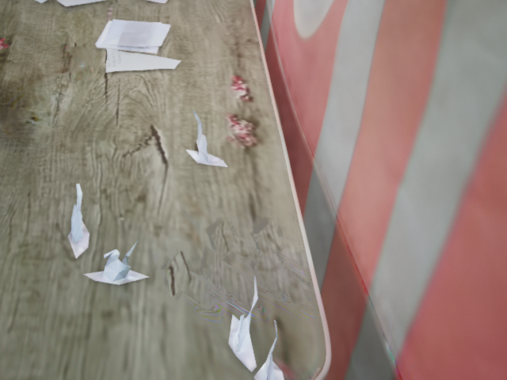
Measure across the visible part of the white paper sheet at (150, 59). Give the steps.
Physical span ≈ 9.7 cm
Edges: (107, 59), (175, 59)
Span in the image = 175 - 107 = 68 px
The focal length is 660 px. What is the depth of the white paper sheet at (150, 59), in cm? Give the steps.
Distance = focal length × physical span / span in the image = 660 × 9.7 / 68 = 94.1 cm
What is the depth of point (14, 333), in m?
0.575
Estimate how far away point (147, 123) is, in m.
0.834
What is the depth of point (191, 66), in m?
0.951
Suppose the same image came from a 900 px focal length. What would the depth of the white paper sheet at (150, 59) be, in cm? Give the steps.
Distance = focal length × physical span / span in the image = 900 × 9.7 / 68 = 128.4 cm
